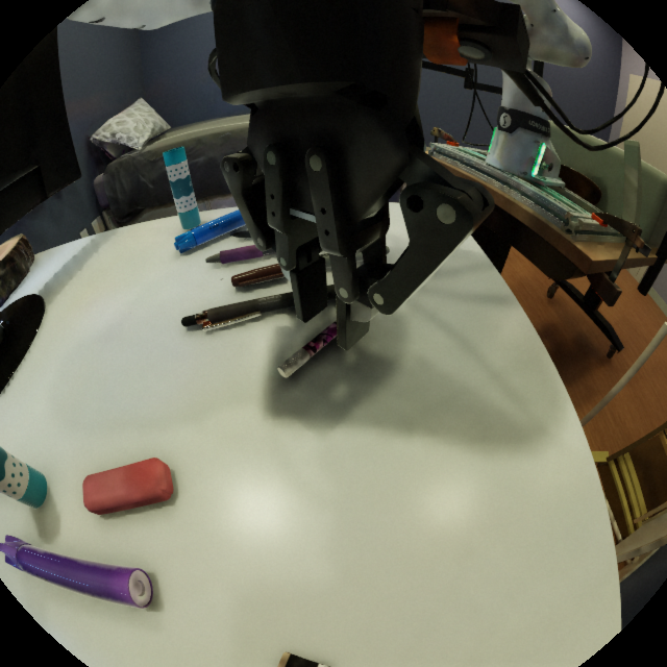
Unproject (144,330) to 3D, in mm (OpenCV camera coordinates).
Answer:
(-146, -2, 187)

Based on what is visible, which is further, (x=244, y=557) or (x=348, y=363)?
(x=348, y=363)

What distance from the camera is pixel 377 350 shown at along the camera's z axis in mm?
173

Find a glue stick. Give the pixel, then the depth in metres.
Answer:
[177,187], 0.266 metres

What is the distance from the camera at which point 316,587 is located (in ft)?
0.277

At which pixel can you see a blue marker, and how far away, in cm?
(193, 238), 26.0 cm

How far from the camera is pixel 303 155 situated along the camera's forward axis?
0.306ft

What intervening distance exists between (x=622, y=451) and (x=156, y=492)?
1.313m

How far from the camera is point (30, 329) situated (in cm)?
18.5

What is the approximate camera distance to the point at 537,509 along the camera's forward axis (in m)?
0.098

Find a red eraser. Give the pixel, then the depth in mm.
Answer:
[133, 485], 100 mm

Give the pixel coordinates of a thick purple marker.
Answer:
(140, 584)

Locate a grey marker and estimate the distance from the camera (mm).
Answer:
[241, 280], 211 mm

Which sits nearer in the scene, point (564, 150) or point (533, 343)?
point (533, 343)

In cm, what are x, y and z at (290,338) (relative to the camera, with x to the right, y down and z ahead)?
(-2.8, 0.3, 18.1)

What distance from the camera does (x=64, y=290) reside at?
0.784 ft

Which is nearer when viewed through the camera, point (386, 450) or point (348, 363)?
point (386, 450)

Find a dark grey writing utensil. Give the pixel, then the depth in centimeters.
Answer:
(247, 311), 18.9 centimeters

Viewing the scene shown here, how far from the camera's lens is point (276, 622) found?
0.235 ft

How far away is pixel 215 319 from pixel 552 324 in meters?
1.641

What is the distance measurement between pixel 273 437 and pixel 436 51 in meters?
0.220

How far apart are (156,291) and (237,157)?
0.527 ft

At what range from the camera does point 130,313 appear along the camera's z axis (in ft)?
0.664
